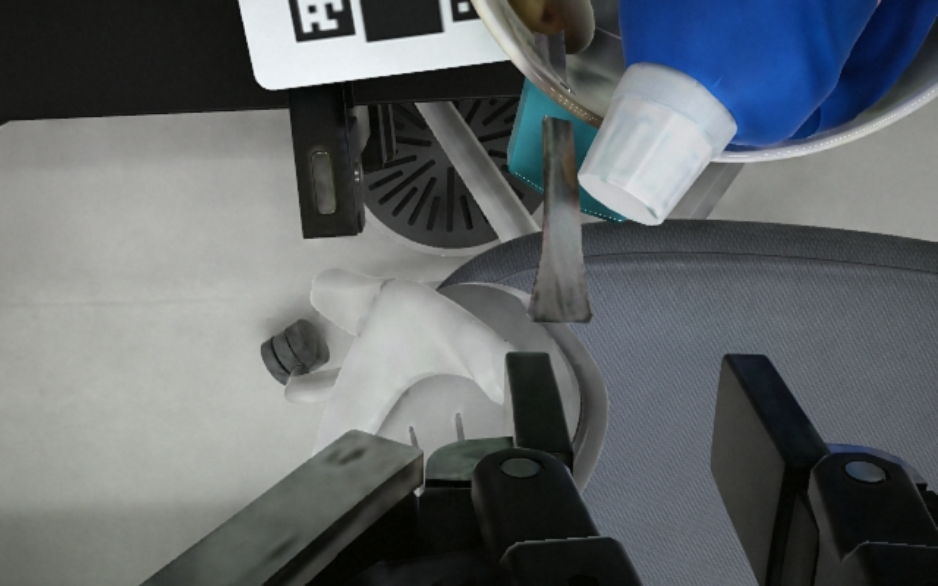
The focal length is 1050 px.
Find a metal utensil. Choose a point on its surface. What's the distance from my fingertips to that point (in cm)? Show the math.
Where the fingertips would meet: pixel (632, 410), depth ~ 17.3 cm
Metal utensil: pixel (560, 220), depth ~ 21.6 cm
Forward = object depth - fingertip depth = 21.6 - 17.3 = 4.3 cm
Right of the fingertips ~ -0.8 cm
Down from the fingertips ~ -3.4 cm
Total distance = sqrt(forward**2 + right**2 + down**2) = sqrt(4.3**2 + (-0.8)**2 + (-3.4)**2) = 5.5 cm
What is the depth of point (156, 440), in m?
1.286
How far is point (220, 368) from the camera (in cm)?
124.7
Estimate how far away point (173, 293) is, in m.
1.208
